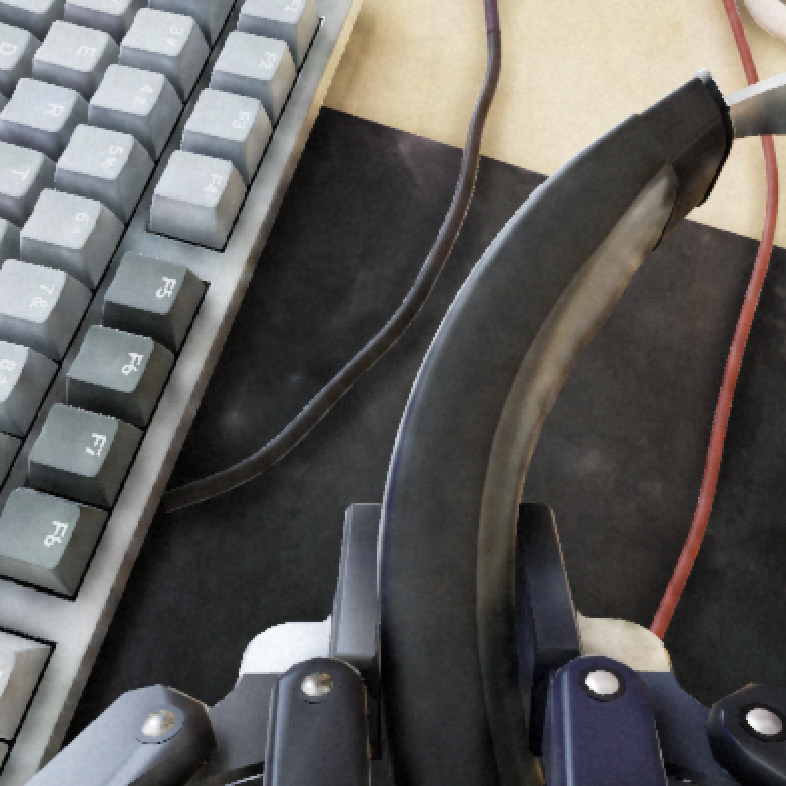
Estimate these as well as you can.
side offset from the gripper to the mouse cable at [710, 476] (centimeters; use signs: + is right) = 7.3
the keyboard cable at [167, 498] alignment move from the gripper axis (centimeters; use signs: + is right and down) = (-6.2, 1.6)
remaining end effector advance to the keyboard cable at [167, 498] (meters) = 0.038
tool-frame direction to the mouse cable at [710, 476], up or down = down
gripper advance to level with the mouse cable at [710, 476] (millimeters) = 69
